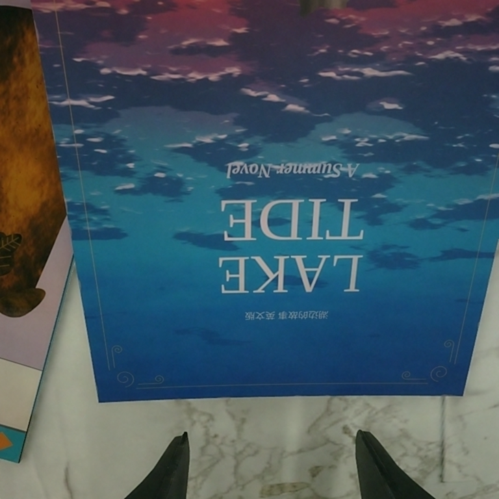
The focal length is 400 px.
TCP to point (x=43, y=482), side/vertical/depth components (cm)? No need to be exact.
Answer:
12cm to the left, 4cm down, 5cm forward
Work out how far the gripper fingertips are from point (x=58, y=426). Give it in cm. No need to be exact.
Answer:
11cm
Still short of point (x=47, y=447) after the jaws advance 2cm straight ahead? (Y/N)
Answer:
Y
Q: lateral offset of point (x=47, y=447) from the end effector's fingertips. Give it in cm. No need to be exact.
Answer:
11cm to the left
